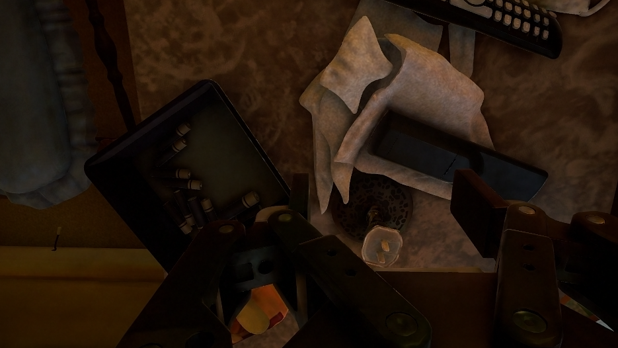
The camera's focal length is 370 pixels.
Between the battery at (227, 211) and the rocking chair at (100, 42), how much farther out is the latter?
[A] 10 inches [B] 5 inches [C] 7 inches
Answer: A
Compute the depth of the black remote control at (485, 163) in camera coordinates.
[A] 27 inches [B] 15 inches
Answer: B
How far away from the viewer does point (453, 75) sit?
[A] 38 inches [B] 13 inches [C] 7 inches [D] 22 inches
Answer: B
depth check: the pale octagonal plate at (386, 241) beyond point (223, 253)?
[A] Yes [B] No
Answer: A
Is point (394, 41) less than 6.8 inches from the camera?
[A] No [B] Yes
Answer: A
